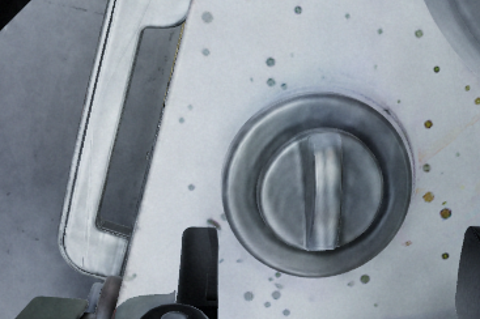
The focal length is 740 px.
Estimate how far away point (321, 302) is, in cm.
21.8
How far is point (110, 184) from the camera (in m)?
0.793
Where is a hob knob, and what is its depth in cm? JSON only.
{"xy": [326, 164], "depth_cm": 18.9}
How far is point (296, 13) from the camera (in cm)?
20.1
